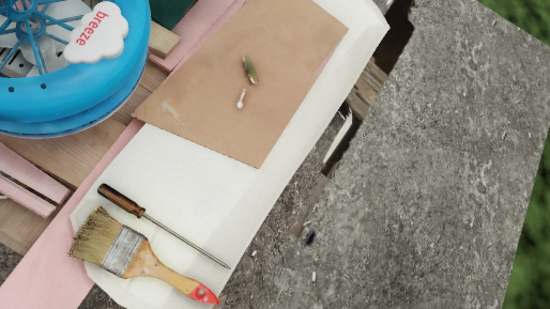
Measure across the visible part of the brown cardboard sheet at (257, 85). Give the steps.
True span ≈ 20.0 cm
Edges: (202, 43), (294, 113)
Apparent span = √((294 - 202)² + (113 - 43)²) = 116 px
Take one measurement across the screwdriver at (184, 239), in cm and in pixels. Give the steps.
True span ≈ 22.6 cm
Edges: (98, 186), (231, 269)
Apparent span = √((231 - 98)² + (269 - 186)²) = 157 px
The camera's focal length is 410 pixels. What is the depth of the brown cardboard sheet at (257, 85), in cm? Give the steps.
Distance from the camera = focal length × true span / apparent span = 410 × 20.0 / 116 = 70.7 cm
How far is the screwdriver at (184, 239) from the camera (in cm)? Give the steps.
Distance from the camera = focal length × true span / apparent span = 410 × 22.6 / 157 = 59.0 cm
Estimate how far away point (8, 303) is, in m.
0.573
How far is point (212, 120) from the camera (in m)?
0.668
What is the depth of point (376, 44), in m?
0.847
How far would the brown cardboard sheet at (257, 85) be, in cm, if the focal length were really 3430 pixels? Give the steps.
Distance from the camera = focal length × true span / apparent span = 3430 × 20.0 / 116 = 591.4 cm
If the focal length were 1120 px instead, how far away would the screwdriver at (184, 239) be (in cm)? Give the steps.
Distance from the camera = focal length × true span / apparent span = 1120 × 22.6 / 157 = 161.2 cm
